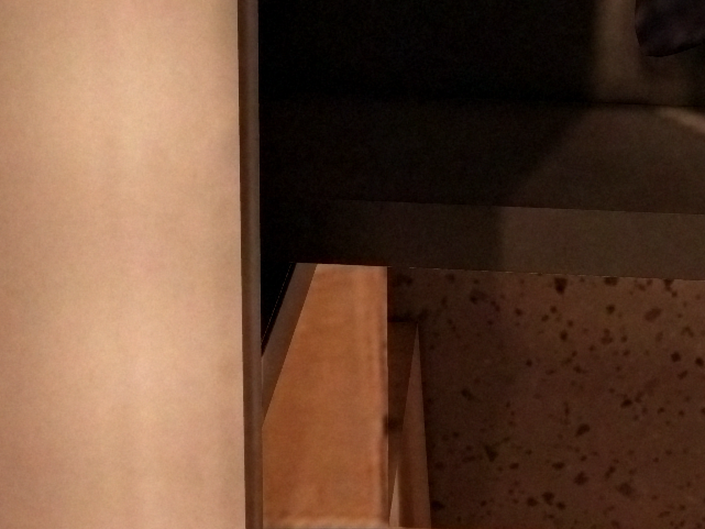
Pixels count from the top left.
What's the depth to pixel <76, 492>?
0.200 m
What's the depth to pixel <582, 92>?
0.406 m
What's the depth to pixel <429, 213>?
0.320 m
What's the depth to pixel <488, 220>?
0.319 m
What's the depth to pixel <178, 188>?
0.182 m
What's the depth to pixel <165, 327>?
0.189 m
How far is pixel <138, 47> from me, looking through this camera?
0.176 m
